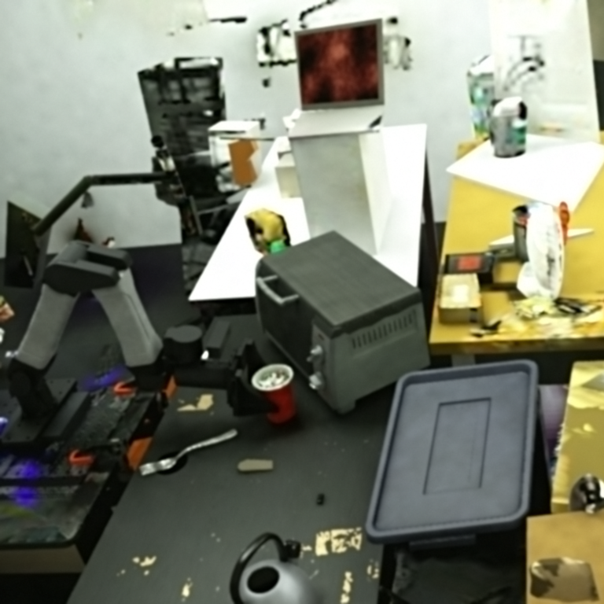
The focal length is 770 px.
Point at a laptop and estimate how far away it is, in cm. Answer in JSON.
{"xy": [330, 71], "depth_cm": 203.8}
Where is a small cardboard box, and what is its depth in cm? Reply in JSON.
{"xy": [453, 295], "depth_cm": 173.6}
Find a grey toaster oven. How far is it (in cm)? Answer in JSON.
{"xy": [340, 329], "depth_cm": 142.5}
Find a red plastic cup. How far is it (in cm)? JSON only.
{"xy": [279, 392], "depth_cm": 147.6}
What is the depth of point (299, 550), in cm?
113.8
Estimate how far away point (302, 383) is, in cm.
162.8
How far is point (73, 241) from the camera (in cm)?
140.3
